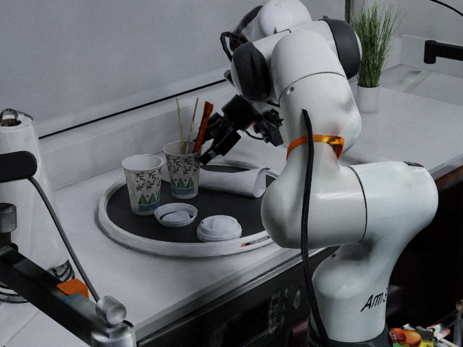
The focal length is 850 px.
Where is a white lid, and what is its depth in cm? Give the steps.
Location: (225, 226)
Edge pixels: (197, 227), (240, 227)
Span in the image = 240 − 197 = 43 px
True span ≈ 8.9 cm
Distance from the camera = focal length × true span ÷ span in the image = 850 × 8.9 ÷ 43 = 175.9 cm
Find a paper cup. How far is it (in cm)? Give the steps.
Location: (147, 168)
Edge pixels: (127, 188), (160, 180)
Span in the image = √((160 − 127)² + (188 − 180)²) = 34 px
True span ≈ 7.3 cm
Distance from the camera = focal length × true span ÷ span in the image = 850 × 7.3 ÷ 34 = 182.5 cm
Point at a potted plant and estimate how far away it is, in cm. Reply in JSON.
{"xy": [369, 90], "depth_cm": 246.5}
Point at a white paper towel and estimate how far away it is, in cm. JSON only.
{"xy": [252, 184], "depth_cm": 189.3}
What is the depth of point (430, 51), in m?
1.704
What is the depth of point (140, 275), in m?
1.651
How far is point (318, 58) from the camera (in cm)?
126.7
